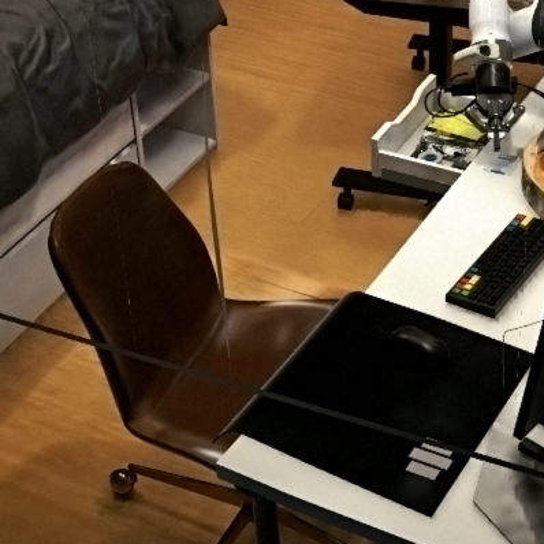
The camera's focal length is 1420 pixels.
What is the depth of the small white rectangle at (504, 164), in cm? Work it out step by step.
Actual size ~ 5.8 cm
Edge pixels: (489, 161), (515, 166)
Size in the image = sqrt((515 - 489)**2 + (166 - 161)**2) = 26 px
Distance = focal length * actual size / size in the image = 1420 * 5.8 / 26 = 316.8 cm
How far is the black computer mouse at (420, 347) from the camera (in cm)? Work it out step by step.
Actual size ~ 11.4 cm
Edge pixels: (392, 333), (447, 360)
Size in the image = sqrt((447 - 392)**2 + (360 - 333)**2) = 61 px
Distance = focal length * actual size / size in the image = 1420 * 11.4 / 61 = 265.4 cm
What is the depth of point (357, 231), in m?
4.138
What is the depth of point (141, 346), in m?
2.896
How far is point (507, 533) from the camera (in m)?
2.202
